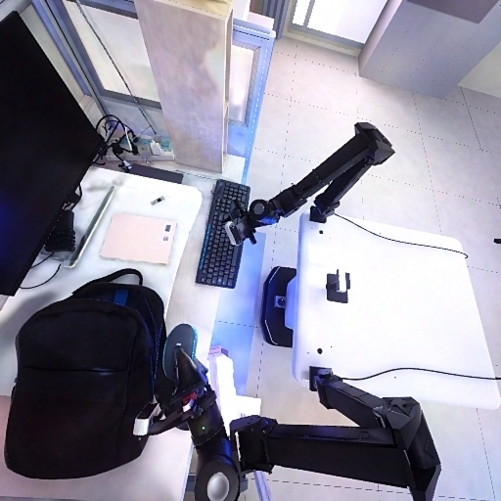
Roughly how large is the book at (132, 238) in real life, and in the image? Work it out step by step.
Real span ≈ 21.6 cm
Edges: (106, 234), (173, 244)
Span in pixels = sqrt((173 - 106)^2 + (244 - 234)^2) = 68 px
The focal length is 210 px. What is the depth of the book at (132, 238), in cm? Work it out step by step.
Distance = focal length * real span / span in pixels = 210 * 21.6 / 68 = 66.7 cm
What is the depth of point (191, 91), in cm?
61.5
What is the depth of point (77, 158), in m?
0.637
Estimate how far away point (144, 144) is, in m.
0.882
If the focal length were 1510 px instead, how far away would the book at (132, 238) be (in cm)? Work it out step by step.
Distance = focal length * real span / span in pixels = 1510 * 21.6 / 68 = 479.6 cm
